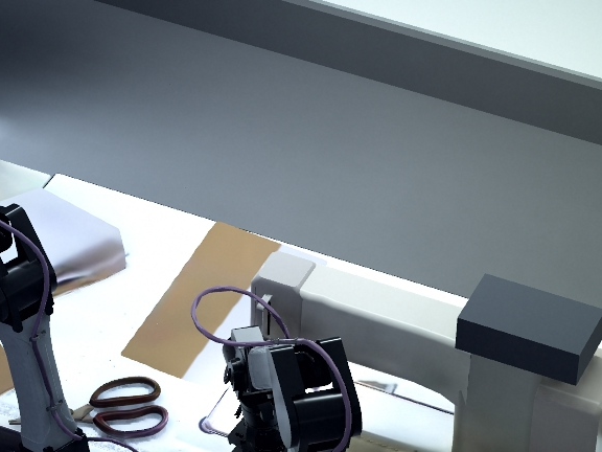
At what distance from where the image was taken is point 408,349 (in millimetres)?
4067

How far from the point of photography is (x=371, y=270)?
451.5 cm

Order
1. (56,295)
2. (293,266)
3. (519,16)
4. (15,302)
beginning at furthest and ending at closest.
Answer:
(519,16)
(56,295)
(293,266)
(15,302)

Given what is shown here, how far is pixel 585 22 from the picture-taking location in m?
5.024

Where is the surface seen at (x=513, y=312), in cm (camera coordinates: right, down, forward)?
(27.9, 11.3, 398.9)

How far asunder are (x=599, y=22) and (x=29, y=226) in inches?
58.16

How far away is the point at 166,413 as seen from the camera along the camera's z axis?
4242 millimetres

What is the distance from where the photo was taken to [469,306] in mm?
3997

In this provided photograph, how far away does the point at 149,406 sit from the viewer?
13.949 ft

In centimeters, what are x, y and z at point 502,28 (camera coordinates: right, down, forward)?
(33.1, -32.4, 500.3)

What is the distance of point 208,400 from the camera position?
428.4 centimetres

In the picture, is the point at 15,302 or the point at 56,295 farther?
the point at 56,295

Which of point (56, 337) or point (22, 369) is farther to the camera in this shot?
point (56, 337)

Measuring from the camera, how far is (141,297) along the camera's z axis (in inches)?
175.29

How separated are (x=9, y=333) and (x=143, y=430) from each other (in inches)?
16.27

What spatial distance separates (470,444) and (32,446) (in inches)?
23.64

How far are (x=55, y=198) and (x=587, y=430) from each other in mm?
1029

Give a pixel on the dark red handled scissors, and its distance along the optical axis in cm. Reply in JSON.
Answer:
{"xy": [100, 425], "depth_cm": 422.1}
